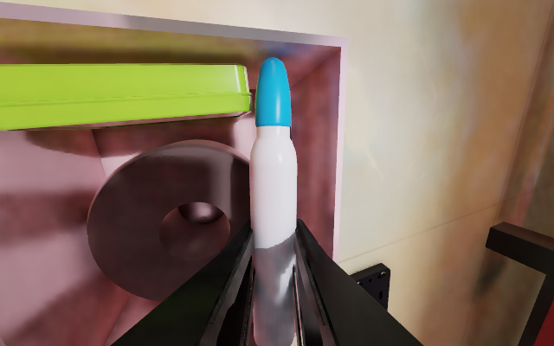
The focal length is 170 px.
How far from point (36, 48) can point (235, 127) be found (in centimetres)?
9.6

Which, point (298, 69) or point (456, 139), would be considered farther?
point (456, 139)

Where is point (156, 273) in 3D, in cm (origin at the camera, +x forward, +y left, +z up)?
(10.6, 7.3, -6.1)

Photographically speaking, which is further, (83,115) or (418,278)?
(418,278)

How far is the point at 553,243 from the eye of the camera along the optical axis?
0.27 meters

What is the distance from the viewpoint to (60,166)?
9.1cm

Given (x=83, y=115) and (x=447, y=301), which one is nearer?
(x=83, y=115)

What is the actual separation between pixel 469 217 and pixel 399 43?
0.31 meters

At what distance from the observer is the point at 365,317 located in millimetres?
39

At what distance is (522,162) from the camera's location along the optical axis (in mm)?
296

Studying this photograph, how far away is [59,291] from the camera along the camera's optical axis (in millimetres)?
82

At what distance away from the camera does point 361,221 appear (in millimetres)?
217

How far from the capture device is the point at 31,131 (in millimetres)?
79

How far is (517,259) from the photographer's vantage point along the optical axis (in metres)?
0.29

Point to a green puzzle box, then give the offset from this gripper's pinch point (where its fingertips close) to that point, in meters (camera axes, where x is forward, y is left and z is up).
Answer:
[36,86], offset (-0.039, 0.080, 0.061)

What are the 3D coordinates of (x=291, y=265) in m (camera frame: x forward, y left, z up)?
(0.084, -0.007, -0.045)

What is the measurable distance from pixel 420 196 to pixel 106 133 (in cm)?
34.1

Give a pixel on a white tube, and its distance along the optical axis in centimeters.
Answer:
[279, 260], 8.0 centimeters

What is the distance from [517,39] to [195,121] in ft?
1.32
